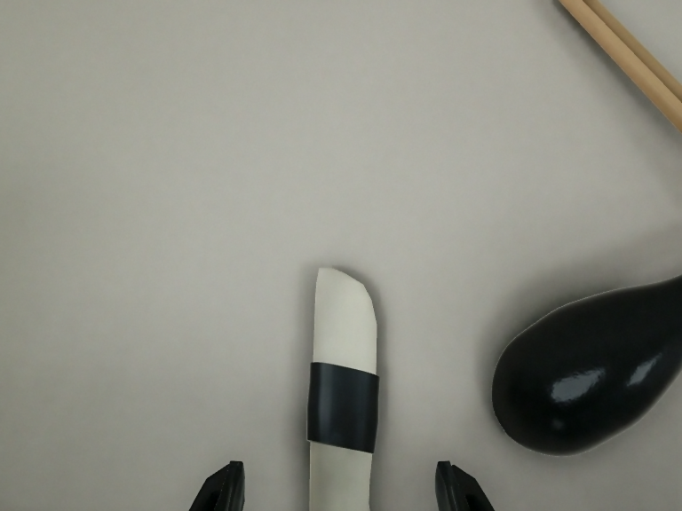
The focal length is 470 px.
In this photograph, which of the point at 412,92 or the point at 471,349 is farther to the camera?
the point at 412,92

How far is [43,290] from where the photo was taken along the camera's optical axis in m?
0.164

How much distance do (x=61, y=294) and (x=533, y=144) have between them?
0.180m

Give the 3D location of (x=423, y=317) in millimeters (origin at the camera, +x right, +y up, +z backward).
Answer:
(28, -21, -161)

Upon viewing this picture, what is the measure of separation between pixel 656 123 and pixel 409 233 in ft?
0.344

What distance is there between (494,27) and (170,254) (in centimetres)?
15.4

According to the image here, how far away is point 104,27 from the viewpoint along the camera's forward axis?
0.188 m

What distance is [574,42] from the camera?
186 millimetres

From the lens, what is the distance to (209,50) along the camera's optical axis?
0.610 ft

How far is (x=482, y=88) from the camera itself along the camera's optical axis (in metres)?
0.182

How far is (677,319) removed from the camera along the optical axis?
13.2 cm

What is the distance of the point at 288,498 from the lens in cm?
14.8

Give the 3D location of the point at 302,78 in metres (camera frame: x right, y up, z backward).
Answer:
(-0.015, 0.069, -0.183)

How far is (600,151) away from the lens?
0.176 metres

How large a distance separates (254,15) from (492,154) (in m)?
0.111

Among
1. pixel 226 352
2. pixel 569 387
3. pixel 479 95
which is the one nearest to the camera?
pixel 569 387
